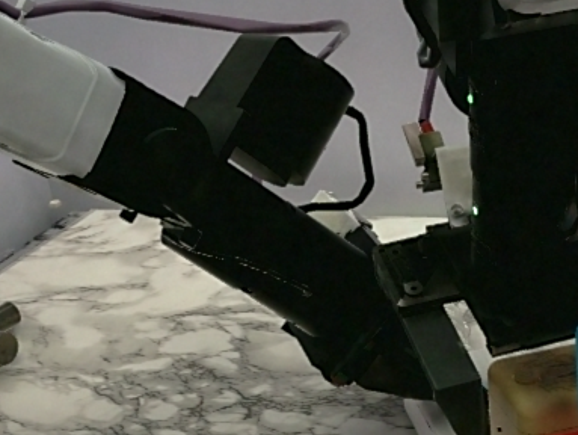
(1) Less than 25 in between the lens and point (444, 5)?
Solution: yes
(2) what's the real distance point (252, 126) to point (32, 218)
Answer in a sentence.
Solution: A string stretched from point (252, 126) to point (32, 218) would measure 25.6 in.
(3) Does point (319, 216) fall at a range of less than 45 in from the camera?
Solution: yes
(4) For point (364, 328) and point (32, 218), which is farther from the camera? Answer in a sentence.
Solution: When point (364, 328) and point (32, 218) are compared by camera distance, the farther is point (32, 218).
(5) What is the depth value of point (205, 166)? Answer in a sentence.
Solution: Along the camera's viewing axis, point (205, 166) is 22.8 in out.
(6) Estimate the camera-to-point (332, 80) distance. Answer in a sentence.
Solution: Seen from the camera, point (332, 80) lies at a depth of 25.0 in.
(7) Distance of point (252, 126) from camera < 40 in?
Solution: yes
